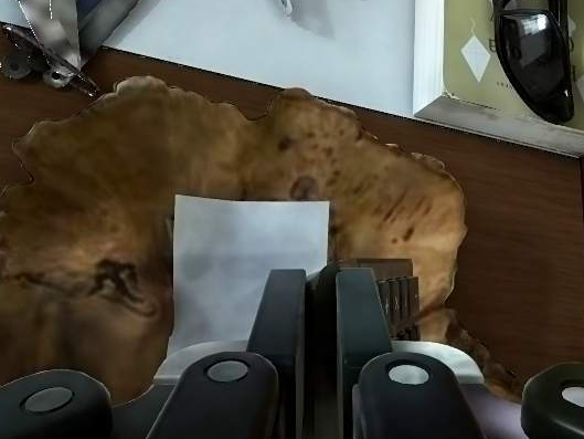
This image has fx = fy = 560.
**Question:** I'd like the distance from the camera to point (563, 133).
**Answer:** Roughly 35.6 centimeters from the viewpoint.

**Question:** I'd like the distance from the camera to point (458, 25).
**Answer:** Roughly 33.6 centimeters from the viewpoint.

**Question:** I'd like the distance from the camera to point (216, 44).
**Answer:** Roughly 32.4 centimeters from the viewpoint.

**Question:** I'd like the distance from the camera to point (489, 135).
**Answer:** Roughly 37.0 centimeters from the viewpoint.

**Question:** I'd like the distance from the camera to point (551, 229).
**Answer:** Roughly 36.9 centimeters from the viewpoint.

